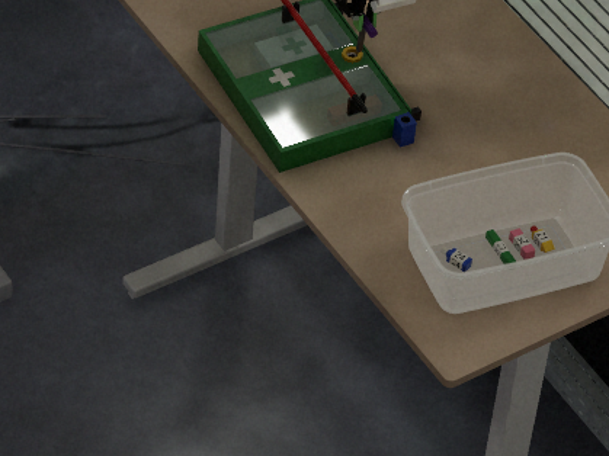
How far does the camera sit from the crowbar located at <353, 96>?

4.47 meters

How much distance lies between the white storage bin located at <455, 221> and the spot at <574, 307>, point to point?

0.25 meters

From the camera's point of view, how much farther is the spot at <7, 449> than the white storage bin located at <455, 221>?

0.75 meters

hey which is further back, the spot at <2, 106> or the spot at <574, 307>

The spot at <2, 106>

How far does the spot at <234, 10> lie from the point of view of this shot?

4.71 meters

